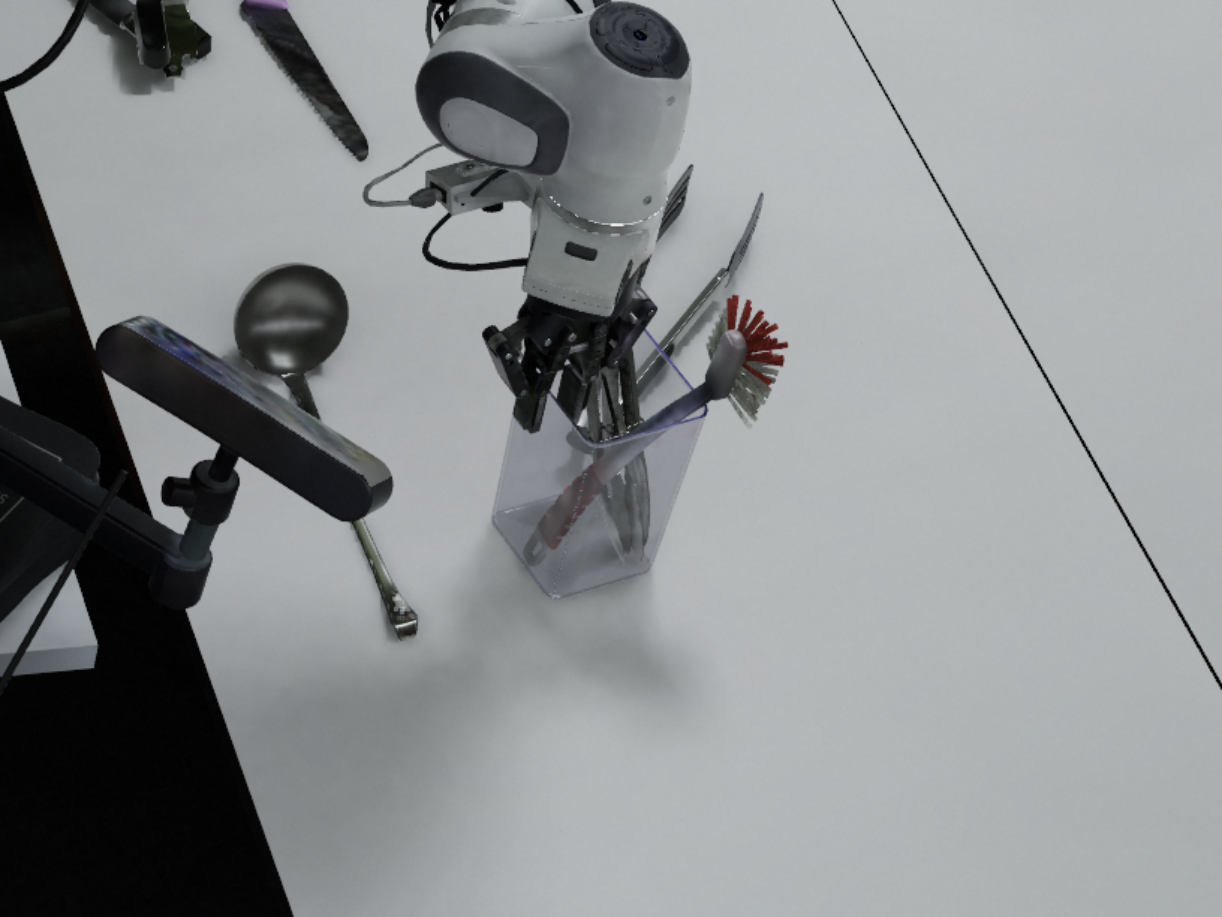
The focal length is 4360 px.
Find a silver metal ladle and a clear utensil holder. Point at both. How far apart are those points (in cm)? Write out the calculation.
Silver metal ladle: pixel (276, 327), depth: about 330.0 cm
Clear utensil holder: pixel (593, 510), depth: about 310.3 cm
Gap in the image plane: about 27.1 cm
Depth gap = 330.0 - 310.3 = 19.7 cm
Total distance = sqrt(gap in the image plane^2 + depth gap^2) = sqrt(27.1^2 + 19.7^2) = 33.5 cm
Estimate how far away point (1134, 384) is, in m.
3.482
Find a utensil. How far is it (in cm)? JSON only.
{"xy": [273, 14], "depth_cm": 360.4}
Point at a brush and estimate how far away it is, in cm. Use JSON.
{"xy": [725, 373], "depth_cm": 308.1}
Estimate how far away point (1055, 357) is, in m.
3.487
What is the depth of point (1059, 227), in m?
3.618
